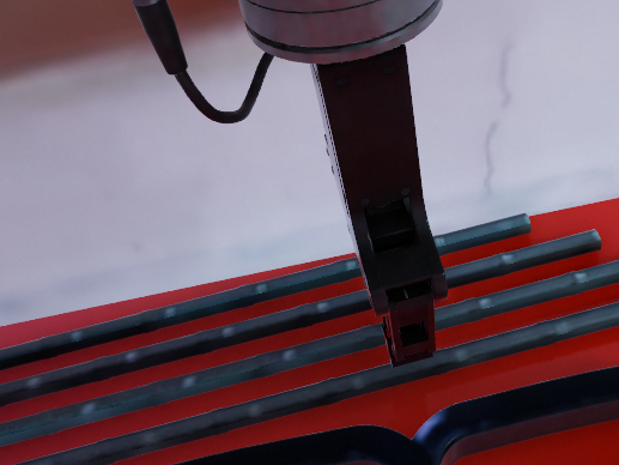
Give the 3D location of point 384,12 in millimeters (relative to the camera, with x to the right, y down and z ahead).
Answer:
(19, -54, 175)

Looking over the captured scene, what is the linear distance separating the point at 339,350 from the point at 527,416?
3.83 inches

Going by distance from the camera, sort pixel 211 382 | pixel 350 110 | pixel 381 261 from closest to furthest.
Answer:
pixel 350 110 < pixel 381 261 < pixel 211 382

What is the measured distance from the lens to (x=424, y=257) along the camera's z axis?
0.750ft

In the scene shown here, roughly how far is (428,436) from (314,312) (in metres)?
0.097

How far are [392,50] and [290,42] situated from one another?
0.028 m

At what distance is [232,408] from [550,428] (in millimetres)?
141

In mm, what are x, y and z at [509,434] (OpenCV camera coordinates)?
(83, 84, 296)

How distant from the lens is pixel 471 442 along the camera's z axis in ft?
0.970

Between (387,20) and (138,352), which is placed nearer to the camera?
(387,20)

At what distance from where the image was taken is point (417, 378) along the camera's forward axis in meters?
0.332

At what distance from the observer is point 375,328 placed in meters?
0.349

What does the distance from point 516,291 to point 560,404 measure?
7.3 centimetres

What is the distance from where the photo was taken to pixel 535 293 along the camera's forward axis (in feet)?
1.136

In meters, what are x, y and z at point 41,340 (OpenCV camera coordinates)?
(-0.138, 0.056, 0.386)

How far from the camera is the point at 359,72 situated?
193 millimetres

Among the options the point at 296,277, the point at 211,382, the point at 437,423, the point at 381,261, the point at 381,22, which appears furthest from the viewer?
the point at 296,277

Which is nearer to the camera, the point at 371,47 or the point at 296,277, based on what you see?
the point at 371,47

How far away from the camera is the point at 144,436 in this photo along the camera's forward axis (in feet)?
1.095

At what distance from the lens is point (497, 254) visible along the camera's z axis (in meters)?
0.367

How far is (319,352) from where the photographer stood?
34.8 cm

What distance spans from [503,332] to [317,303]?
0.094m

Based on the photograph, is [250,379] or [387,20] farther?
[250,379]
